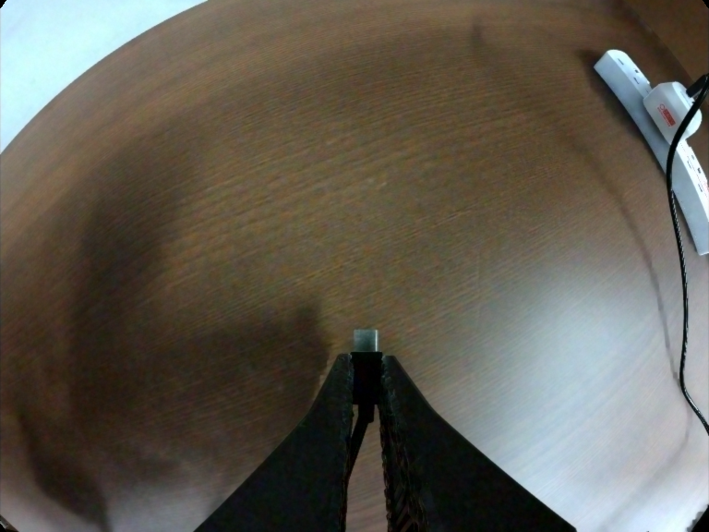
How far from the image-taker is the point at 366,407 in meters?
0.09

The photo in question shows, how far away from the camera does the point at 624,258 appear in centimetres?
13.5

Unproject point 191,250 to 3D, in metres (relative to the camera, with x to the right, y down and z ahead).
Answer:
(-0.078, -0.007, 0.129)

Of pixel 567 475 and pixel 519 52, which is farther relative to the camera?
pixel 519 52

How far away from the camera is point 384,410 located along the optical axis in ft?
0.25

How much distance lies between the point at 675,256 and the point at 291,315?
0.28 m

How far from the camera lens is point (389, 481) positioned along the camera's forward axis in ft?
0.23

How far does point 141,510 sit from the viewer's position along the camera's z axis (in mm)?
99

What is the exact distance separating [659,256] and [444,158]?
0.18 m

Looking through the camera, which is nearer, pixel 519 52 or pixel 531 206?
pixel 531 206

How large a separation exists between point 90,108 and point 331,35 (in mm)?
194

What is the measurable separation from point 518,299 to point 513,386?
0.04 meters

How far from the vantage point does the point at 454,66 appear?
0.516ft

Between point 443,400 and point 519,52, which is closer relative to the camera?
point 443,400

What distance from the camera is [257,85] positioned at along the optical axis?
15.0 cm

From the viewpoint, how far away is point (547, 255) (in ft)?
0.44

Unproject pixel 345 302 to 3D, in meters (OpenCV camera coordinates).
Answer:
(-0.004, 0.015, 0.127)
